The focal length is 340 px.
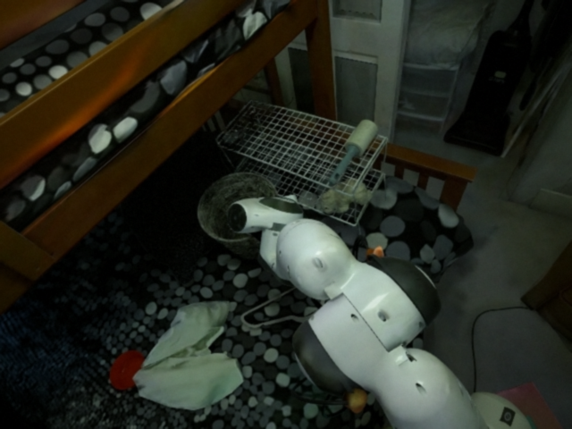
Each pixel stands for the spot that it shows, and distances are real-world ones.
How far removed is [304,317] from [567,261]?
1146 mm

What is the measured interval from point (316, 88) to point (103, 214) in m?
0.905

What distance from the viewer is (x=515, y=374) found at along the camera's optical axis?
160.5 centimetres

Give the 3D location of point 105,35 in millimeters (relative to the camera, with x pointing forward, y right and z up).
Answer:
(620, -333, 331)

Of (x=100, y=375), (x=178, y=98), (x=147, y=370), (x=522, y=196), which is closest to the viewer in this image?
(x=178, y=98)

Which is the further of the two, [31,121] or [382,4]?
[382,4]

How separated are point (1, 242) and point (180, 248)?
0.759 m

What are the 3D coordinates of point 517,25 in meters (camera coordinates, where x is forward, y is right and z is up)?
(1.980, 1.362, 1.115)

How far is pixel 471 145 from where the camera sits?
2429 mm

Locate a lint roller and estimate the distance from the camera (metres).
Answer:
(363, 129), 1.027 metres

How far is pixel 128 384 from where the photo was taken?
1115 mm

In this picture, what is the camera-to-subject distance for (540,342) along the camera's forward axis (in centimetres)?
166.6

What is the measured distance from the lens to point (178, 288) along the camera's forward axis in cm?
130.6

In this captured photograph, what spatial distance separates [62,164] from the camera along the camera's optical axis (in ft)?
1.921

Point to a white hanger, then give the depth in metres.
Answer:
(267, 323), 1.137 metres

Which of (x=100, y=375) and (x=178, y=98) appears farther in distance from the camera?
(x=100, y=375)

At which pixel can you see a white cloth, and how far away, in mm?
(193,379), 1045 mm

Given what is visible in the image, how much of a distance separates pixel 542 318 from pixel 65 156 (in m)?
2.149

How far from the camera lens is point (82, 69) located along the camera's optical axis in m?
0.563

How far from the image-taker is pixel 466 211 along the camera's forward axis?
7.103 ft

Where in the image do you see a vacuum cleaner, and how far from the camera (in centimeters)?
[500, 54], 208.6 centimeters
